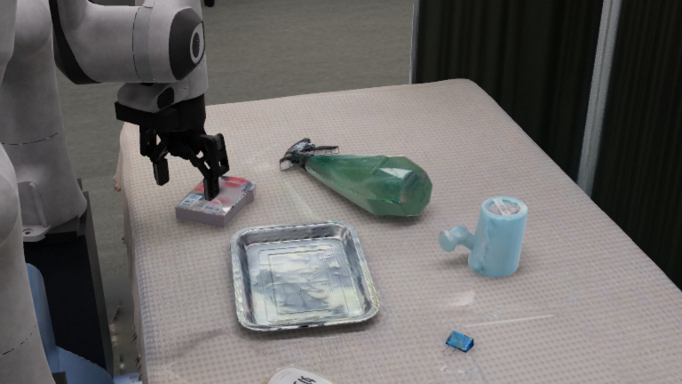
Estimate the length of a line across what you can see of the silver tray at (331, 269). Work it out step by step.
Actual size ≈ 18.6 cm
Edge pixels: (233, 281), (368, 268)
Size in the image = sqrt((368 - 233)^2 + (281 - 268)^2) = 136 px
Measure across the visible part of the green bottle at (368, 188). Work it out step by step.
Actual size ≈ 8.8 cm
Edge pixels: (368, 154), (368, 211)
Size in the image = 211 - 154 = 57 px
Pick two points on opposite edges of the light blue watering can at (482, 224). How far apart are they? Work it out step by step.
Actual size ≈ 10.4 cm
Edge pixels: (474, 271), (487, 200)
Size in the image = sqrt((487 - 474)^2 + (271 - 200)^2) = 72 px
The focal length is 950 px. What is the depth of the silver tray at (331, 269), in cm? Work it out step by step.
Depth = focal length * actual size / size in the image = 950 * 18.6 / 136 = 129.9 cm
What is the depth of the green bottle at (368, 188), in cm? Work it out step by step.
Depth = focal length * actual size / size in the image = 950 * 8.8 / 57 = 146.7 cm
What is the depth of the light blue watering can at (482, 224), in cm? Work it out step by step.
Depth = focal length * actual size / size in the image = 950 * 10.4 / 72 = 137.2 cm
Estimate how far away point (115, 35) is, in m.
1.164
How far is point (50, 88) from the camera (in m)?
1.363
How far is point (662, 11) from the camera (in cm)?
182.8
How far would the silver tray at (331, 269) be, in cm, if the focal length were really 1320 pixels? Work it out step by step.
Depth = focal length * actual size / size in the image = 1320 * 18.6 / 136 = 180.5 cm
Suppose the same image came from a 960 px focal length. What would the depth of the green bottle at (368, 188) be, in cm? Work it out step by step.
Depth = focal length * actual size / size in the image = 960 * 8.8 / 57 = 148.2 cm
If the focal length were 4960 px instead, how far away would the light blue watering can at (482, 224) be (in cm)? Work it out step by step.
Depth = focal length * actual size / size in the image = 4960 * 10.4 / 72 = 716.4 cm
